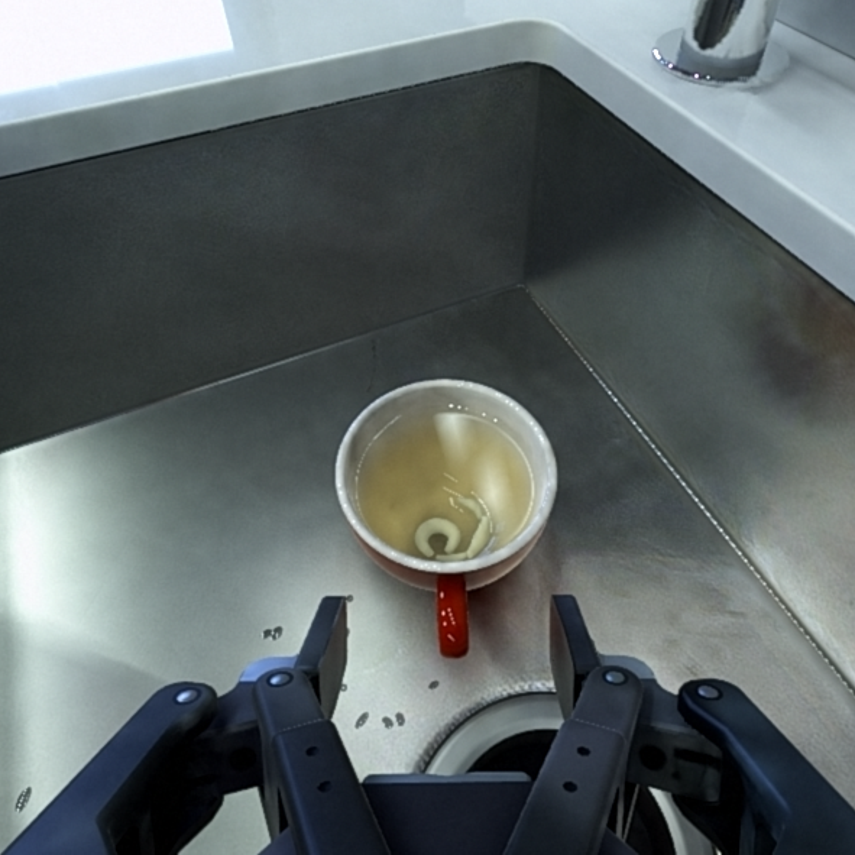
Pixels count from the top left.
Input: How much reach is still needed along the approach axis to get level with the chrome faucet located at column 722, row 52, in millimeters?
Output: 102 mm
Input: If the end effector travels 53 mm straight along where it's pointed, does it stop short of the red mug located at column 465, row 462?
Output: Yes
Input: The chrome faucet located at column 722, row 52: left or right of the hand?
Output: Right
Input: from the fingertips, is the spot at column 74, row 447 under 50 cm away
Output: Yes
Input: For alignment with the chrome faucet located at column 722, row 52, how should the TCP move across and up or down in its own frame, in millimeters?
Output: Right: 107 mm, up: 185 mm
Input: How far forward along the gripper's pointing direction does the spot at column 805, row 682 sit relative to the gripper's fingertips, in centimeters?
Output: 6.8 cm
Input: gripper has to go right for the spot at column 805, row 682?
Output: Yes
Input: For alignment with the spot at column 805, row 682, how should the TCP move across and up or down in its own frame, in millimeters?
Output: Right: 147 mm, down: 67 mm
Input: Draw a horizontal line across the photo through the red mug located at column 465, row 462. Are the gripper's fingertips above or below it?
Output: Below
